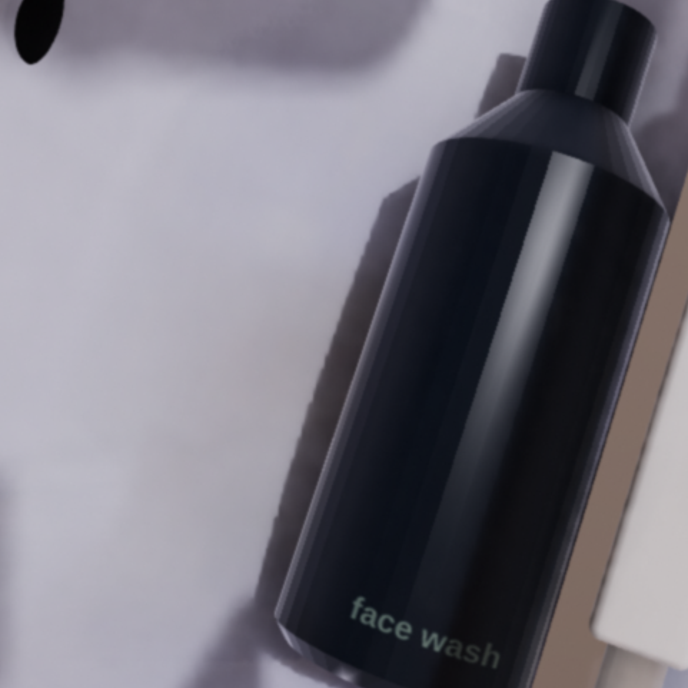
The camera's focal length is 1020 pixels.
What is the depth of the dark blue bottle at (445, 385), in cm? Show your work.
Actual size ≈ 5.7 cm
Opposite edges: (360, 357), (604, 438)
Size in pixels = √((604 − 360)² + (438 − 357)²) = 257 px
Distance from the camera = focal length × actual size / size in pixels = 1020 × 5.7 / 257 = 22.6 cm
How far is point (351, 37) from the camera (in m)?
0.265
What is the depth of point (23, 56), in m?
0.216
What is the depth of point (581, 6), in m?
0.240
